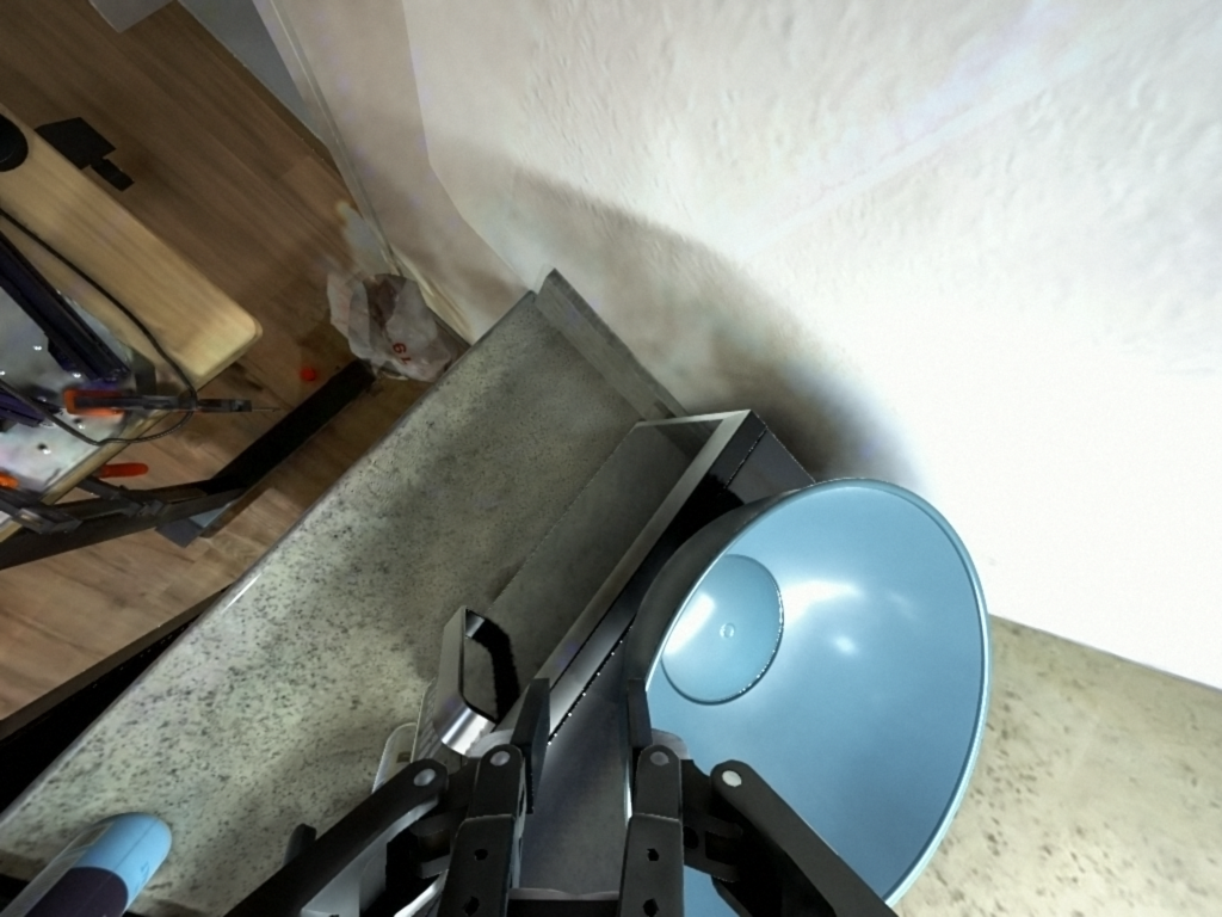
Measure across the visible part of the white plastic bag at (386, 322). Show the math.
Physical size ~ 30.9 cm
Edge pixels: (349, 311), (452, 341)
Apparent size = sqrt((452 - 349)**2 + (341 - 311)**2) = 107 px
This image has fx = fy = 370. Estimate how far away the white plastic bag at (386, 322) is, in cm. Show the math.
Distance = focal length * physical size / apparent size = 370 * 30.9 / 107 = 106.9 cm
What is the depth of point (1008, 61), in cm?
13.0
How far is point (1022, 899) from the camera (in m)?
0.289
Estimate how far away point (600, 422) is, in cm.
58.8
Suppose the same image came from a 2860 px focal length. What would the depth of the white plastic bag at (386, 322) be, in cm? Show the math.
Distance = focal length * physical size / apparent size = 2860 * 30.9 / 107 = 825.9 cm
